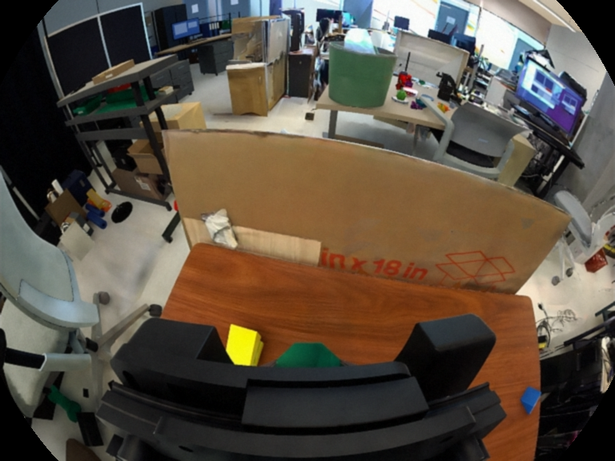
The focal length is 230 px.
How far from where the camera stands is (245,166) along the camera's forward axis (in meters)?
0.259

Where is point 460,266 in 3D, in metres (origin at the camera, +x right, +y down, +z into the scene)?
(0.225, 0.053, 0.290)

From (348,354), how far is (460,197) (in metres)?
0.224

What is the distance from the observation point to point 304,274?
30.7cm

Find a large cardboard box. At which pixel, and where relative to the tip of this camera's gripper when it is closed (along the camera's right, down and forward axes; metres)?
(438, 246), offset (0.174, -0.069, 0.136)

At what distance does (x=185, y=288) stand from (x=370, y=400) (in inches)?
12.43

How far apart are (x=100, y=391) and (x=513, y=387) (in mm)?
1376

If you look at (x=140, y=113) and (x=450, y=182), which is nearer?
(x=450, y=182)

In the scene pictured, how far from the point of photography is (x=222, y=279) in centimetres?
29.7

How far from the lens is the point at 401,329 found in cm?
26.2

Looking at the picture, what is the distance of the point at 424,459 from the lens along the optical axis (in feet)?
0.081

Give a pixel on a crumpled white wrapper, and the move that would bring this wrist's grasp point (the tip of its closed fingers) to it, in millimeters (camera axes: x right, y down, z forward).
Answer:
(220, 224), offset (-123, -99, 178)

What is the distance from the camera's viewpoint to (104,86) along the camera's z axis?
622mm

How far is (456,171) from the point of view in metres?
0.210

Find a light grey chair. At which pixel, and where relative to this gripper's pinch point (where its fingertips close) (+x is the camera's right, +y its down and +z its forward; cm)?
[564,206], offset (181.2, -26.2, 77.6)

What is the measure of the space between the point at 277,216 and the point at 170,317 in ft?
0.653

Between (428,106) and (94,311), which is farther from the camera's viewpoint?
(428,106)

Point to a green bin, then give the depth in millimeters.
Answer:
(357, 76), 906 millimeters

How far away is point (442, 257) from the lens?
0.939 feet

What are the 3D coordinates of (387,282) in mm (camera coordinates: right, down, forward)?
(110, 72, 302)

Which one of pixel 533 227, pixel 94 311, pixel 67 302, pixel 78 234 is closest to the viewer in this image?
pixel 533 227
